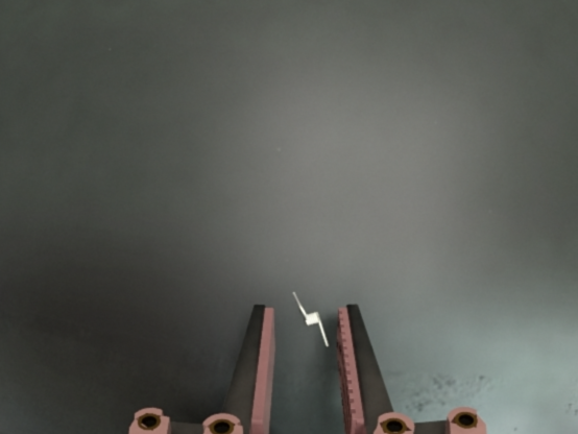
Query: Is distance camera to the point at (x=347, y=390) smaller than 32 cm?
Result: yes
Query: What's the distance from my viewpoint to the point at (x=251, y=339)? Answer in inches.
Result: 6 in
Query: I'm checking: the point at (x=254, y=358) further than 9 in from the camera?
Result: no
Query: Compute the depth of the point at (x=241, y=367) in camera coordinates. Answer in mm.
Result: 134 mm
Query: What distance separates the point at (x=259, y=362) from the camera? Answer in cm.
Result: 14 cm
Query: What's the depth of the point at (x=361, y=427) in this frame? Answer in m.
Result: 0.11 m
